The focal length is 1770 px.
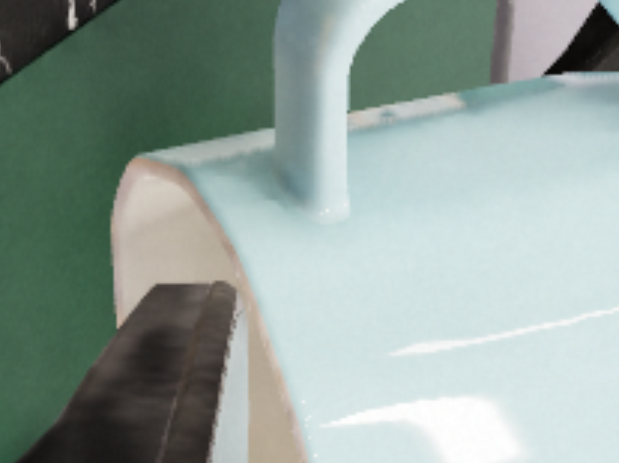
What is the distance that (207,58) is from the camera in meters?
0.639

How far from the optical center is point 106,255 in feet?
2.026

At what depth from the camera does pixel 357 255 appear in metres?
0.231

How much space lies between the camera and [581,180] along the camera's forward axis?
9.66 inches

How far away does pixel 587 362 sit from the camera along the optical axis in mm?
235

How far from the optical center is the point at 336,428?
0.221m

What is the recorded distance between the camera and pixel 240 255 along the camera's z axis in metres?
0.228

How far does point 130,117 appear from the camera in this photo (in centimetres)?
60.4
